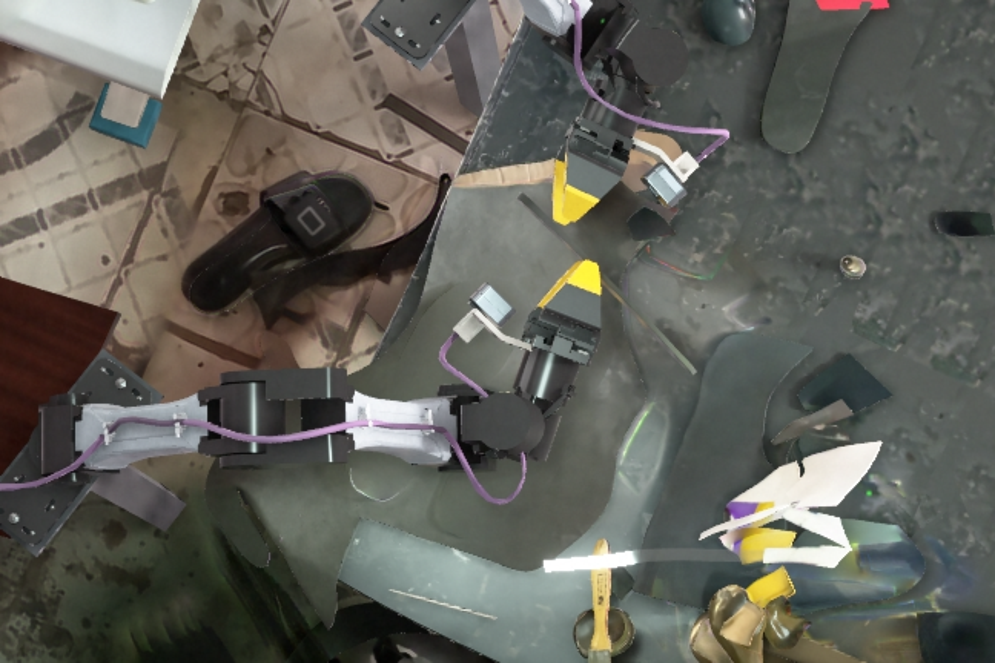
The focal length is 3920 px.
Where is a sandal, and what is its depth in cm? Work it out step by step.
Pixel: (340, 198)
Edges: (190, 286), (365, 188)
Span in the image = √((365 − 190)² + (286 − 188)²) = 201 px
Actual span ≈ 24.8 cm
Depth = focal length × actual span / span in the image = 3920 × 24.8 / 201 = 483.7 cm
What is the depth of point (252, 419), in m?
3.712
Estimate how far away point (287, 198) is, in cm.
482.5
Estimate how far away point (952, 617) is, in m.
4.001
